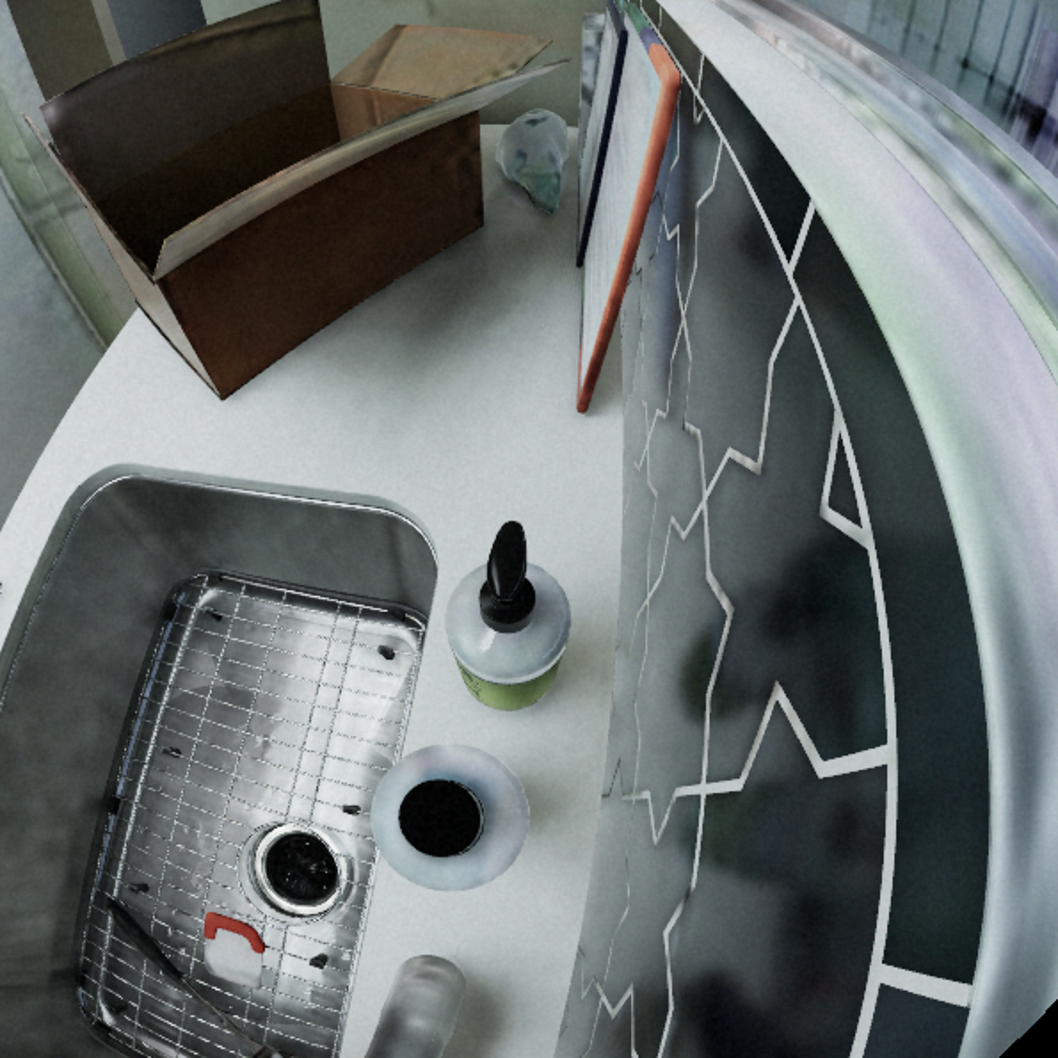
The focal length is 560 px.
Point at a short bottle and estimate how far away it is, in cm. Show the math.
Position in the image: (493, 655)
Endpoints: (448, 636), (568, 636)
Size in the image = 568 - 448 = 120 px
Physical size ≈ 6.1 cm
Depth = focal length * physical size / size in the image = 560 * 6.1 / 120 = 28.5 cm
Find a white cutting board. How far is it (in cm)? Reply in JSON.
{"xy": [625, 217], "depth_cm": 35.4}
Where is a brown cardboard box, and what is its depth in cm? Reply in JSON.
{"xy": [274, 223], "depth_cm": 46.8}
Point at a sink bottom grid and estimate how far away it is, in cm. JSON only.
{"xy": [134, 888], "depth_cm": 42.6}
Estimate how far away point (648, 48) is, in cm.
29.7
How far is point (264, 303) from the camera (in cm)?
51.6
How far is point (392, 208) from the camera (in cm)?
56.4
